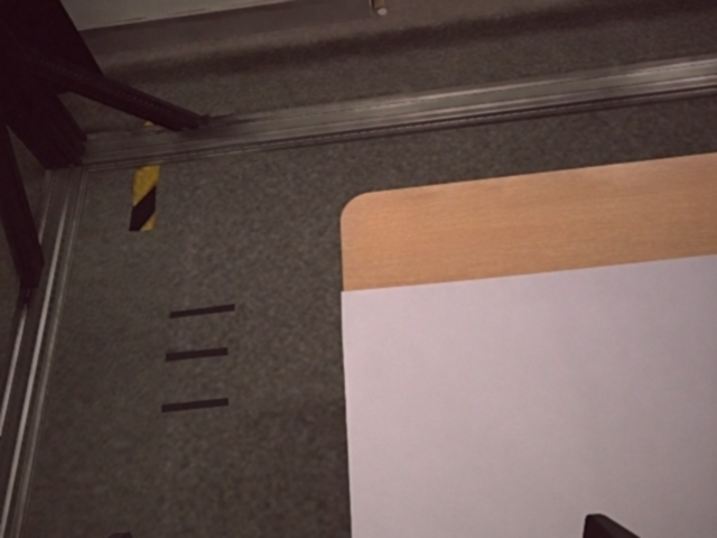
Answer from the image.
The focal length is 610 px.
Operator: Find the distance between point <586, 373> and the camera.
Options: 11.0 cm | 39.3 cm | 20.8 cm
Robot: 39.3 cm
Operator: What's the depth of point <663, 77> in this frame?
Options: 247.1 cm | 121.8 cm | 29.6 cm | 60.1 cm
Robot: 121.8 cm
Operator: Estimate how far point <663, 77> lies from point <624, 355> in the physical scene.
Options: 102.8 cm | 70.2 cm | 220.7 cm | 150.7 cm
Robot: 102.8 cm
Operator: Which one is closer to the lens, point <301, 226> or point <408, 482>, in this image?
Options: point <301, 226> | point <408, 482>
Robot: point <408, 482>
